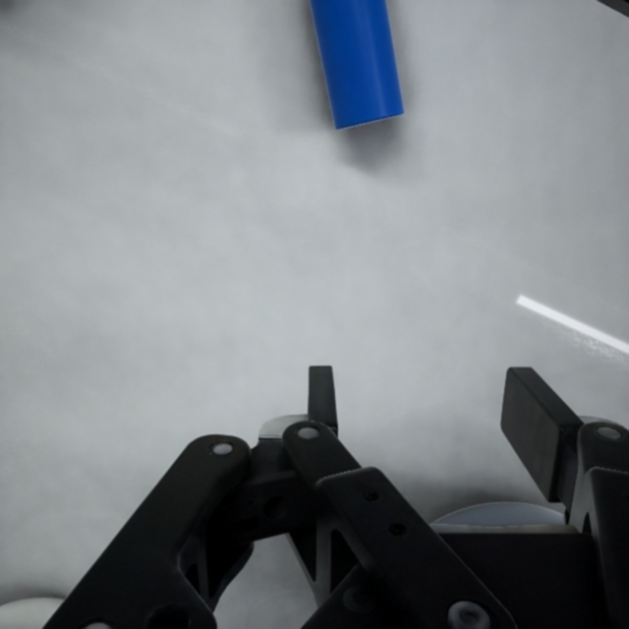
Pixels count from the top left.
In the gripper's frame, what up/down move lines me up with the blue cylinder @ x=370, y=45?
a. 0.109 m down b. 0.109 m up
b.
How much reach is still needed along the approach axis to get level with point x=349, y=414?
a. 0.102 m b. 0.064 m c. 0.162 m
a.
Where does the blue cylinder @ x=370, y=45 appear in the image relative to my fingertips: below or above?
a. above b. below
a.
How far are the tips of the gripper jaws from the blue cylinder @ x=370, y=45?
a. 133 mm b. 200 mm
a.
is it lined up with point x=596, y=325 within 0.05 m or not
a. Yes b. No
b.
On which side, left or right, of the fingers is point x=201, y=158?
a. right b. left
b.
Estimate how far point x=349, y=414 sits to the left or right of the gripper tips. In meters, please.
0.012 m to the left
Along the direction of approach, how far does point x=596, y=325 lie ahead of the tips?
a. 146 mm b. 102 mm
b.
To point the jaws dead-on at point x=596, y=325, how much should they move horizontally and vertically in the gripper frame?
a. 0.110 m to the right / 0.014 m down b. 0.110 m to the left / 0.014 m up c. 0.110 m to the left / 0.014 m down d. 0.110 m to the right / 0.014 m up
a.
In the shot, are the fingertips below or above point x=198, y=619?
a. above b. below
a.
